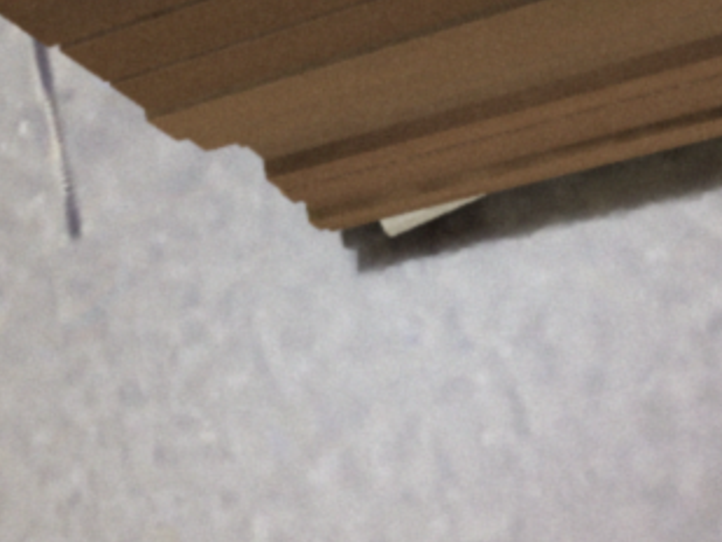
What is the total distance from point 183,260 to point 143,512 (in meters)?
0.09

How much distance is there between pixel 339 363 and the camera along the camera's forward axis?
0.24 metres

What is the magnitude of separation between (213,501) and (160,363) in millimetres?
54

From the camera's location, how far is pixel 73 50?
0.10 m

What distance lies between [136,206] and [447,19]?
0.19m

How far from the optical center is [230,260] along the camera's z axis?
0.847 feet

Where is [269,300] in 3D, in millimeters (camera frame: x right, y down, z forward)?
(-33, 10, 252)

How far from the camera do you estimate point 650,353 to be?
0.715 feet

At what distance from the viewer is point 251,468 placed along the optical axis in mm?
244

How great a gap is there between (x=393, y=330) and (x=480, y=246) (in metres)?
0.04

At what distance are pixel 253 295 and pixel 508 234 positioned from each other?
92 mm

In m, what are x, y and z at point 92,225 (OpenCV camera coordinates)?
(-0.105, -0.018, 0.275)

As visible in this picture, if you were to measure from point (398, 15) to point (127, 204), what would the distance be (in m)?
0.19

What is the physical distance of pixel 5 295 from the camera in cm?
28.0

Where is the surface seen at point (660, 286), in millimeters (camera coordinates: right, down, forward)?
(93, 5, 220)

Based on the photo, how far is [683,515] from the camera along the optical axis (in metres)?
0.21

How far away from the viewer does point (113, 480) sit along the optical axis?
0.842ft

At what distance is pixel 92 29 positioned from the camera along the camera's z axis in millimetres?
100
